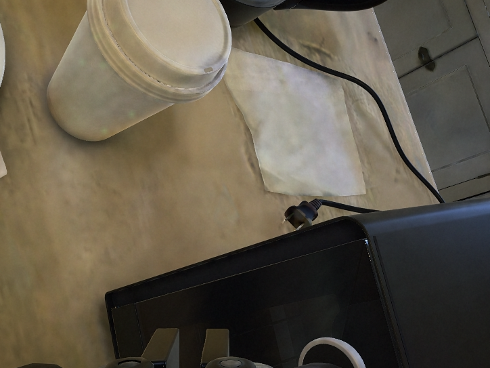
| jaw tips to the white paper napkin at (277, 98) forward along the gripper's pointing direction | 36.0 cm |
| the point at (313, 89) distance (gripper tips) | 44.0 cm |
| Euclidean distance to the point at (321, 219) from fingertips | 36.4 cm |
| the white paper napkin side relative to gripper (left/right) | right |
| the white paper napkin height off gripper centerline, wrist view | up 13.7 cm |
| the point at (101, 362) left/right of gripper | left |
| the point at (101, 362) distance along gripper axis | 17.8 cm |
| Cam view up-or-down from the tool axis for the point at (101, 362) | down |
